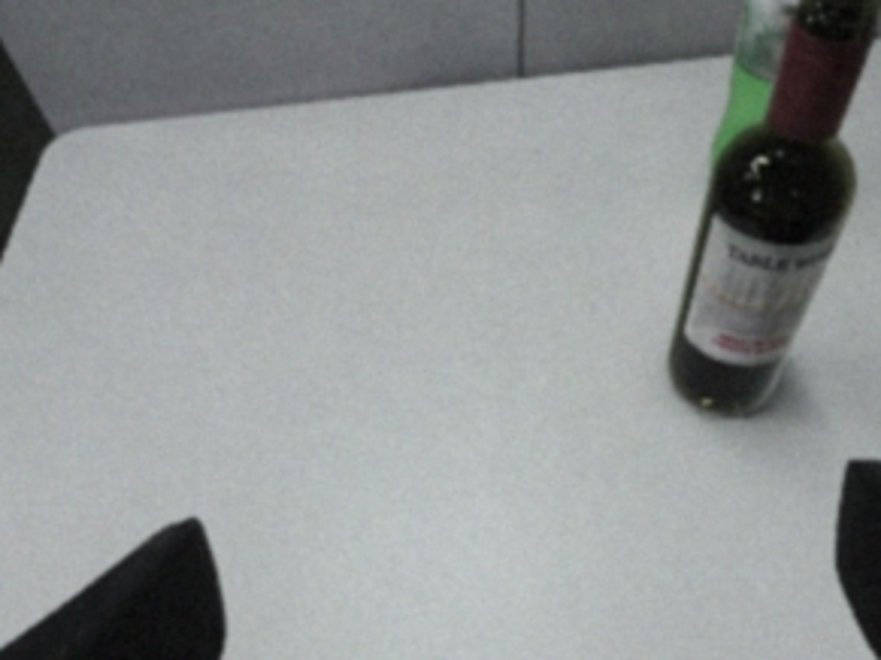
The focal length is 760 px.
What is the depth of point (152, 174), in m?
0.589
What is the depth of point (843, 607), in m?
0.360
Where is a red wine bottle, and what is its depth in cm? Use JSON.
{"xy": [788, 234], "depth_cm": 31.8}
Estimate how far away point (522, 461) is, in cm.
41.7
